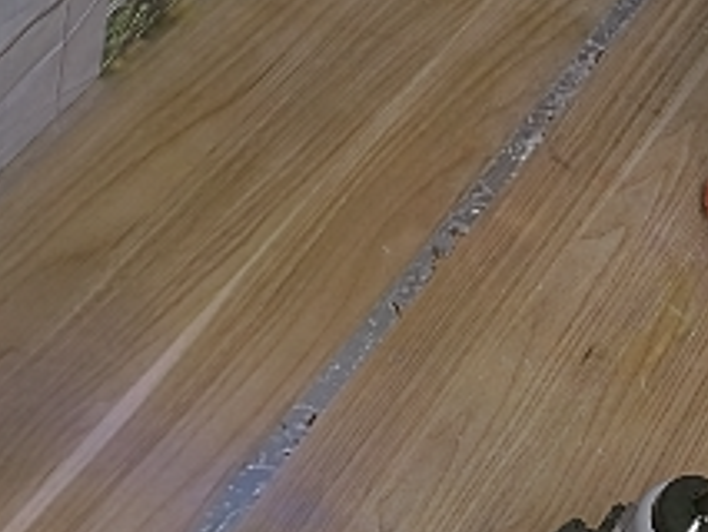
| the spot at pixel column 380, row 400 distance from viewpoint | 4.1 feet |
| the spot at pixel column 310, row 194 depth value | 4.4 feet |
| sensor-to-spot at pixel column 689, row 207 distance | 4.6 feet |
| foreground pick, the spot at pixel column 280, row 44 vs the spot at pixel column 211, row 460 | The spot at pixel column 211, row 460 |
